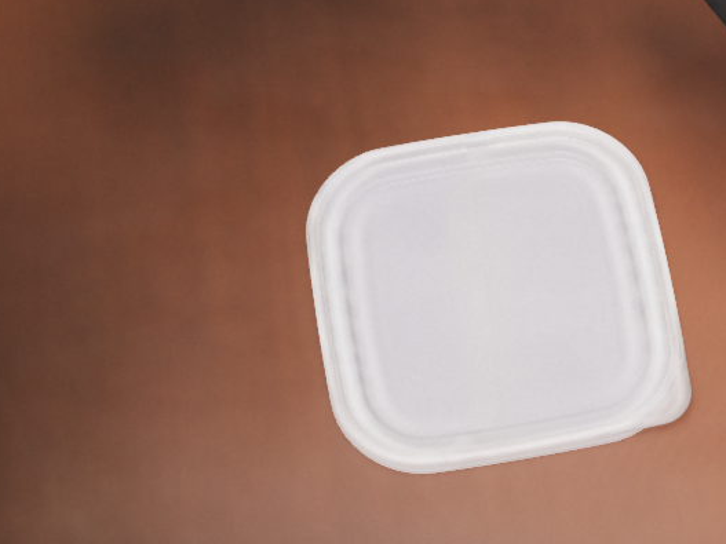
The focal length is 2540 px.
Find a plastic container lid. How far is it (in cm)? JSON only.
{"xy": [526, 328], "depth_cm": 83.6}
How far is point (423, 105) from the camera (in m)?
0.877
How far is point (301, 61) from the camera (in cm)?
88.3
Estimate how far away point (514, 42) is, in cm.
89.0
